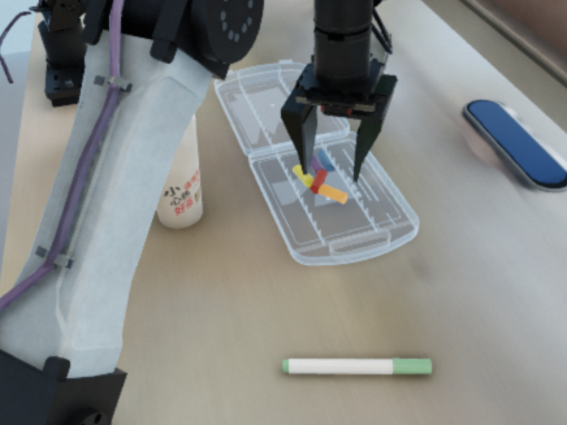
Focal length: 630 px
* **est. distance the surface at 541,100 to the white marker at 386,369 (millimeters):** 370
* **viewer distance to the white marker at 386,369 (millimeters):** 536
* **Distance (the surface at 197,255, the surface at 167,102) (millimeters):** 321
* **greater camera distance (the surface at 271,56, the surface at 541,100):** surface at 271,56
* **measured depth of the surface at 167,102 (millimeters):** 366
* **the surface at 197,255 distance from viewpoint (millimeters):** 667
